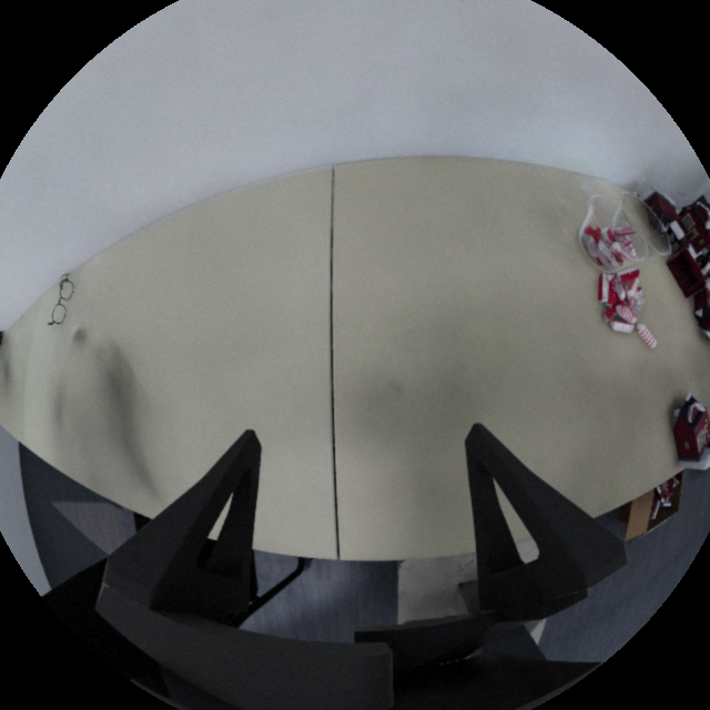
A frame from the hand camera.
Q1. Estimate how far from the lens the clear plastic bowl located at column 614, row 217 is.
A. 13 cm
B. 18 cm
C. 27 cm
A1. C

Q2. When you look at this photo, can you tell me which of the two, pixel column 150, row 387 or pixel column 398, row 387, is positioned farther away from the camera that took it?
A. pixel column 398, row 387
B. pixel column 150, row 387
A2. B

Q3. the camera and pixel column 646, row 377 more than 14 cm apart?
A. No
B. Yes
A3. B

